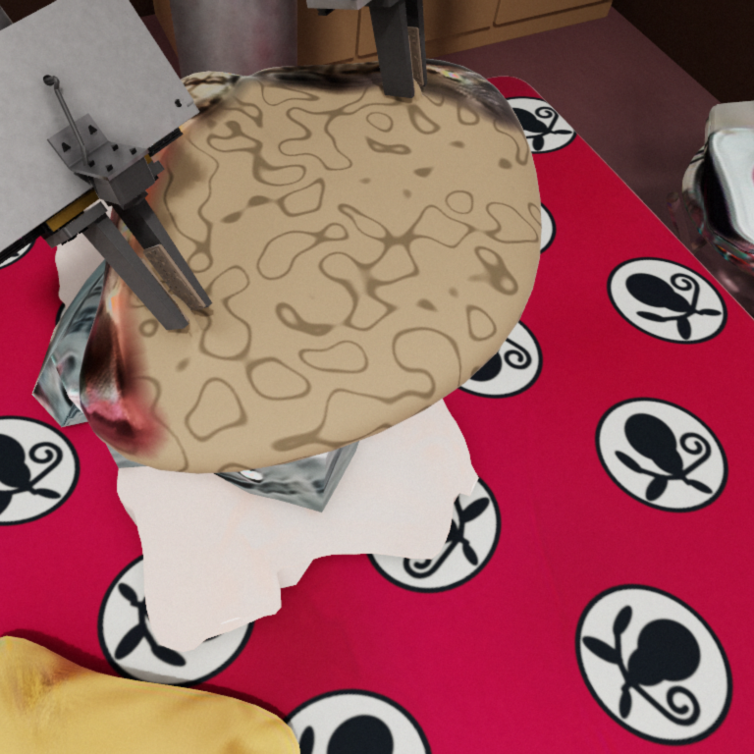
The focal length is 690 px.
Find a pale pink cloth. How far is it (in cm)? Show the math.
Position in the image: (245, 543)
Opposite edges: (143, 562), (477, 478)
Apparent size = √((477 - 143)² + (562 - 478)²) = 344 px
Real size ≈ 28.7 cm
Depth = focal length × real size / apparent size = 690 × 28.7 / 344 = 57.6 cm
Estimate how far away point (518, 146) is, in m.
0.560
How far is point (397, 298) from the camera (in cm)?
45.5
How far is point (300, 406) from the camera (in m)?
0.418
